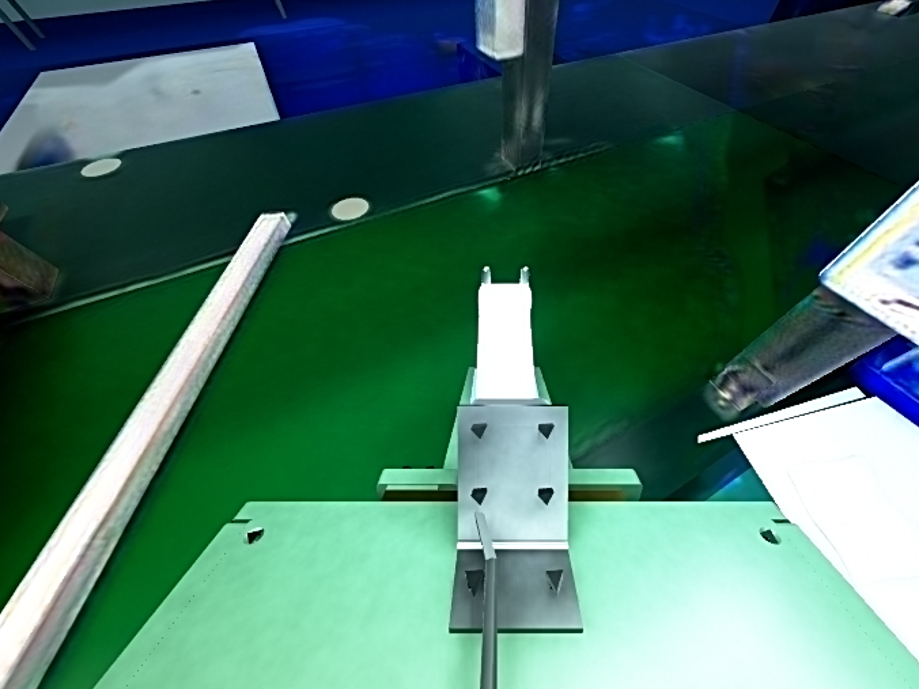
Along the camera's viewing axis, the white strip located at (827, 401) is 27cm out.
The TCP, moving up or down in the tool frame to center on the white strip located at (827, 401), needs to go 6cm down.
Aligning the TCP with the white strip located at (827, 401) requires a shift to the right.
